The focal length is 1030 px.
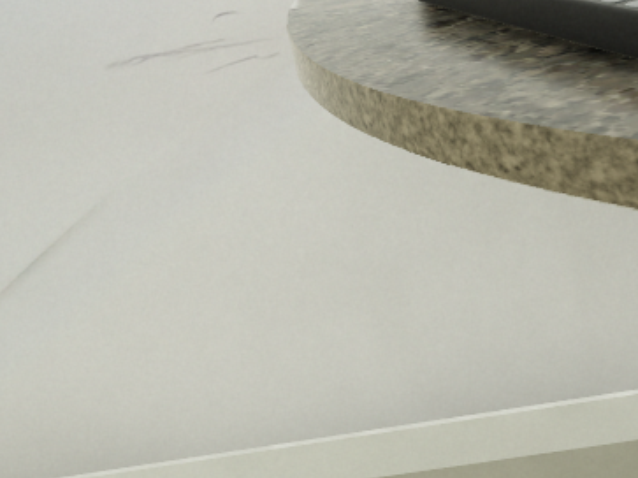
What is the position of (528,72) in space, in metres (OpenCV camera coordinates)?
(0.064, -0.051, 0.322)

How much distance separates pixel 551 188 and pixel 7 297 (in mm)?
1119

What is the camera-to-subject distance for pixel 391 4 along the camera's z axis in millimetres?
468

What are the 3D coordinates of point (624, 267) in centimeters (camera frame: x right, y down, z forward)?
(36.7, 3.6, 126.0)

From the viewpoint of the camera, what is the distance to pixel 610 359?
1.309 m

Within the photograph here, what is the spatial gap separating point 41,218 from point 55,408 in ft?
0.904

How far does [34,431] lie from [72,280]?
0.242m

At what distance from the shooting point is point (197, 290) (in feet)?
4.217

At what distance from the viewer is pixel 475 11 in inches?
15.81

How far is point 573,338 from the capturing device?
4.261 ft

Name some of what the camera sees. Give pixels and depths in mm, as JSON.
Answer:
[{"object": "black remote control", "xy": [635, 6], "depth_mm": 303}]

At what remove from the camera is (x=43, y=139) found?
1.212 metres

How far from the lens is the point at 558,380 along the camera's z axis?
52.09 inches

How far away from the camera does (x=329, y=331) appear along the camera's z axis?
1.303m
